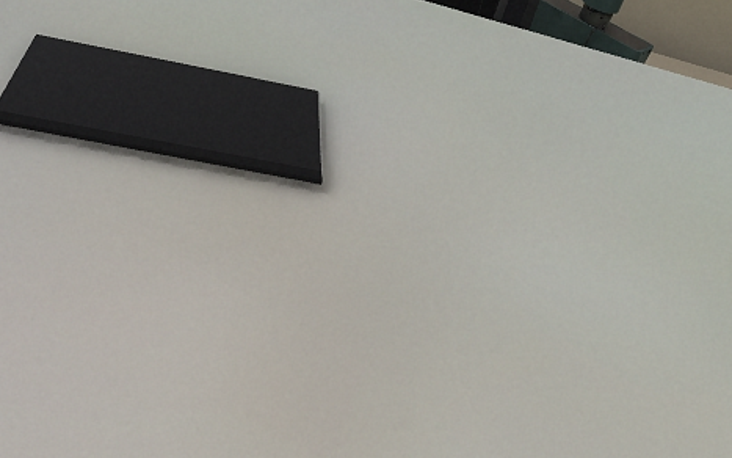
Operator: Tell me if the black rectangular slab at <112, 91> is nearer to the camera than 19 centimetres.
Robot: Nope.
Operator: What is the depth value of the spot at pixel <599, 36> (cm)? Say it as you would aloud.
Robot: One hundred seven centimetres.
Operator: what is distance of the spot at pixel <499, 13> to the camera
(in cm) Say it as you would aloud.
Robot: Seventy-four centimetres.
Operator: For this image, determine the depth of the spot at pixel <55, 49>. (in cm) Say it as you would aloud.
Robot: Forty-six centimetres.
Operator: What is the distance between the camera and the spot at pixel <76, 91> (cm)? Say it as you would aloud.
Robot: Forty-three centimetres.
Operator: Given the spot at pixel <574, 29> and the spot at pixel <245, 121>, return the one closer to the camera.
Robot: The spot at pixel <245, 121>.
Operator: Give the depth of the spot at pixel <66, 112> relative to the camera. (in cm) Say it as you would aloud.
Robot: Forty-two centimetres.
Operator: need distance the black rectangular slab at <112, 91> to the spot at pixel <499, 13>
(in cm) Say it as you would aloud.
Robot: Forty-one centimetres.
